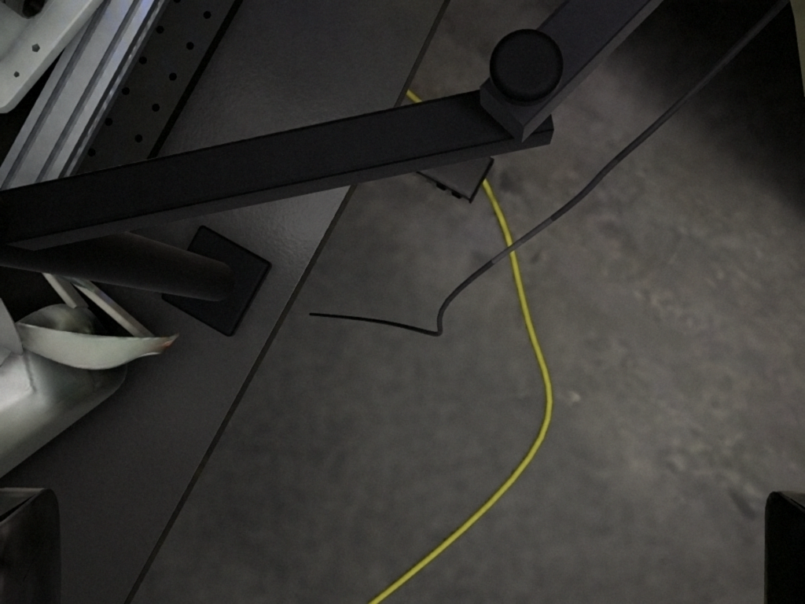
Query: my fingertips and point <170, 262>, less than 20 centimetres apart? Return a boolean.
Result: false
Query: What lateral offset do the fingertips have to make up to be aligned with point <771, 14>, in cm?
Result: right by 19.3 centimetres
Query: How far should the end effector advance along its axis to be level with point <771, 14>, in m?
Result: about 0.367 metres
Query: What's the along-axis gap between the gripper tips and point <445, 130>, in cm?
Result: about 20.4 centimetres
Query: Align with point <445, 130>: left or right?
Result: right
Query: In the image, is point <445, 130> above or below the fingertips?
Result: above
